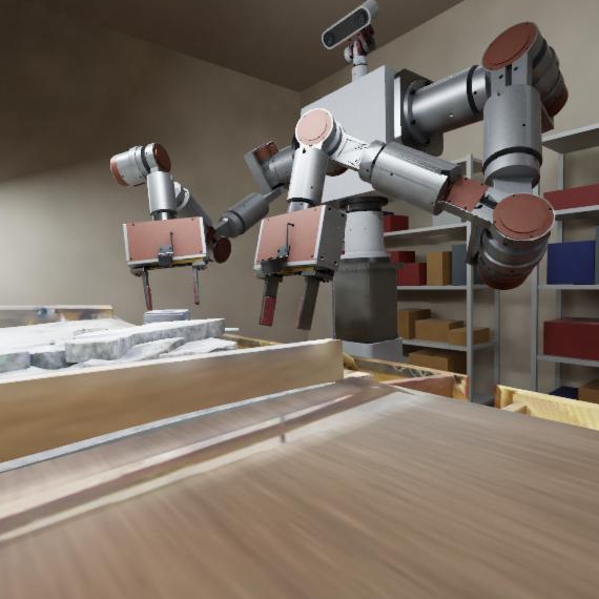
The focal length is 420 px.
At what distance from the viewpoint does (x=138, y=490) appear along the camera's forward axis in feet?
0.616

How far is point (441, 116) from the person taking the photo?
2.827 feet

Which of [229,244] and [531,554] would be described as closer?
[531,554]

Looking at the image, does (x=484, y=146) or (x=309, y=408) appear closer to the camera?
(x=309, y=408)

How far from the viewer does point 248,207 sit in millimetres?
1246

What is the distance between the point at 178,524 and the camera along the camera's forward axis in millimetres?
160

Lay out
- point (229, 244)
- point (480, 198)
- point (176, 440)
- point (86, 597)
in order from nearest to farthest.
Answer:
point (86, 597), point (176, 440), point (480, 198), point (229, 244)

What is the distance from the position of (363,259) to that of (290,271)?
0.461 m

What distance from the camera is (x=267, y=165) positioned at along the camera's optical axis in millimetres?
1330

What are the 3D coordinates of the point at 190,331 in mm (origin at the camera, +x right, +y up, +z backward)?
(-156, -46, -592)

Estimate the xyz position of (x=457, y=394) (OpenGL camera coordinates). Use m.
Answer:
(0.242, -0.146, -0.635)

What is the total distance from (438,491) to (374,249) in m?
0.902

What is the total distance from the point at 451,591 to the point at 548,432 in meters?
0.152

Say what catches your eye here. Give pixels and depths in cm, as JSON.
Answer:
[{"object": "stone slab", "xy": [96, 344], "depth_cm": 46.1}]

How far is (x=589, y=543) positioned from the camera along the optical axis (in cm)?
14.1

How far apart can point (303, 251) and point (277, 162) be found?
778mm

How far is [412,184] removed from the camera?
57.9 cm

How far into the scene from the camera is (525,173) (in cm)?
61.4
